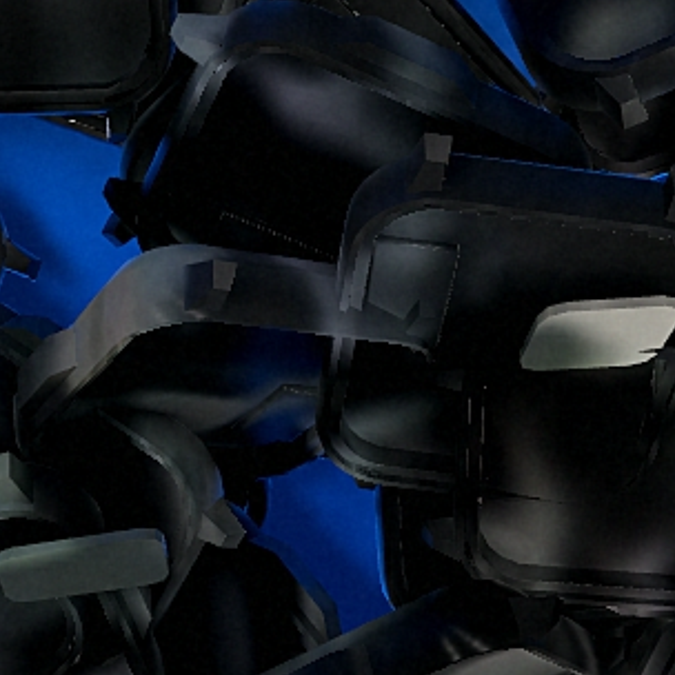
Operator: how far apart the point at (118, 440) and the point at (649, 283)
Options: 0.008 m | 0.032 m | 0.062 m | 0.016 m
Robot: 0.062 m
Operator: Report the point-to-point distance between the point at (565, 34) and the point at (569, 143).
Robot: 0.015 m
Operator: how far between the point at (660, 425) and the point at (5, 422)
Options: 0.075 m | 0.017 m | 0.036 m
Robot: 0.075 m
